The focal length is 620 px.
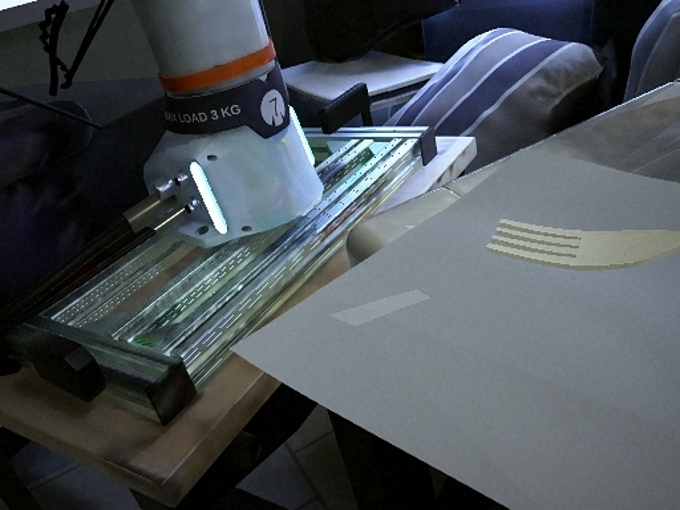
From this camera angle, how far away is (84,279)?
1.968ft

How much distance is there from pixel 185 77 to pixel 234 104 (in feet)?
0.159

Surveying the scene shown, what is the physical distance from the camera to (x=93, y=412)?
0.530 metres

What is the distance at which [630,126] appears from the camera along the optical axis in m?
0.300

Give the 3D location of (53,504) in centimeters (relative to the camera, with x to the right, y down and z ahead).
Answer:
(-66.0, 57.5, 143.6)

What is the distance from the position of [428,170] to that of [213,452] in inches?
18.10

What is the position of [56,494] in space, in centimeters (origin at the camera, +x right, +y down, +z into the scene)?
(-66.5, 56.2, 145.9)

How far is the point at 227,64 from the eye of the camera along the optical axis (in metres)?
0.551

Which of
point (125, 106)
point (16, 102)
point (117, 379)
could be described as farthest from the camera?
point (125, 106)

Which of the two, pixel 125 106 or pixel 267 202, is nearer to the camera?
pixel 267 202

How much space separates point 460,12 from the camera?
1.717 metres

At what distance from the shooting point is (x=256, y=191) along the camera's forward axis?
0.608 meters

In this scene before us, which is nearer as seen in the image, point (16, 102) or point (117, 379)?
point (117, 379)

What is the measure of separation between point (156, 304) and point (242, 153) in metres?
0.165

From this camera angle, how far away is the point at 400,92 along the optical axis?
1.569m

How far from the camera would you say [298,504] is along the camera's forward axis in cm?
129.1

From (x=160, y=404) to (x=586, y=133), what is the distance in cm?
36.1
